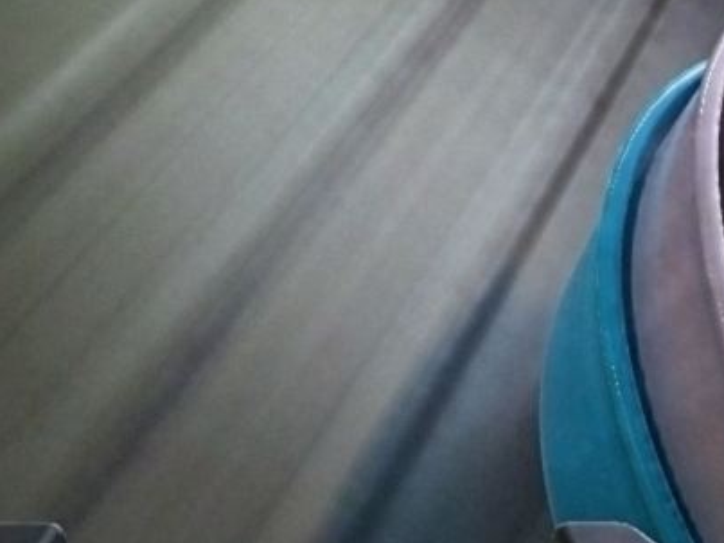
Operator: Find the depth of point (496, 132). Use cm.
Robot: Approx. 20.5 centimetres
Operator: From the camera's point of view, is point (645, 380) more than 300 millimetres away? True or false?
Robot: False
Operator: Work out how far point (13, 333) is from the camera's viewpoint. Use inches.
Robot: Approx. 5.9 inches
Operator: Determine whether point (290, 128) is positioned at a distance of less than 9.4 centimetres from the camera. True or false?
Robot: False
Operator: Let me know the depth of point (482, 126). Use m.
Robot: Approx. 0.204 metres
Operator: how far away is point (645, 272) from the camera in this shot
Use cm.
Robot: Approx. 13.7 centimetres
